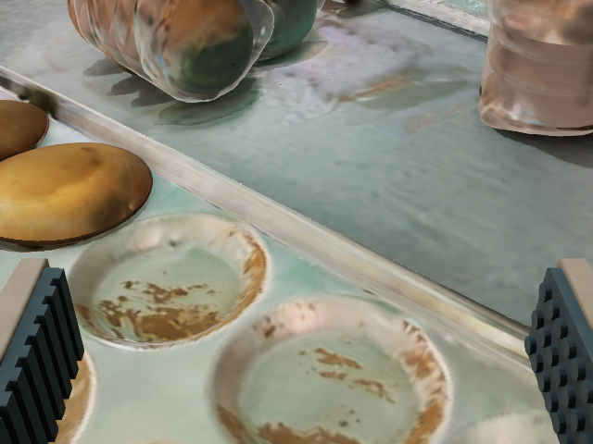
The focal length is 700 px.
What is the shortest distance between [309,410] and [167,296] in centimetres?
10.3

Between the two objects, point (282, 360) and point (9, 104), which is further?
point (9, 104)

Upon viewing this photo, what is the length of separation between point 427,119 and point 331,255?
0.753 ft

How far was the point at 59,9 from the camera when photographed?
29.33 inches

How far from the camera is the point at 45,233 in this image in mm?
375

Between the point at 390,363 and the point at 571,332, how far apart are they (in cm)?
22.5

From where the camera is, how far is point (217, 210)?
400 millimetres

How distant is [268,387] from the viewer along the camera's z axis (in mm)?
314

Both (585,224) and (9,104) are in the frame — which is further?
(9,104)

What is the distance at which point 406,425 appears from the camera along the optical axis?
0.295 m

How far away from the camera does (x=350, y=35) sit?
67.9cm

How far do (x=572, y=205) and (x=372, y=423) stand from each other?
241mm

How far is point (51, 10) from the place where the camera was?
74.3 centimetres

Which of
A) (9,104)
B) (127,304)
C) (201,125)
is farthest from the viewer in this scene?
(201,125)

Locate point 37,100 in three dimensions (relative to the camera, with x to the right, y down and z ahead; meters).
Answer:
(-0.184, -0.087, 0.500)

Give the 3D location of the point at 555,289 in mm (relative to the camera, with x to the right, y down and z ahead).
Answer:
(40, 11, 110)

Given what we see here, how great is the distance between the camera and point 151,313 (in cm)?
35.2
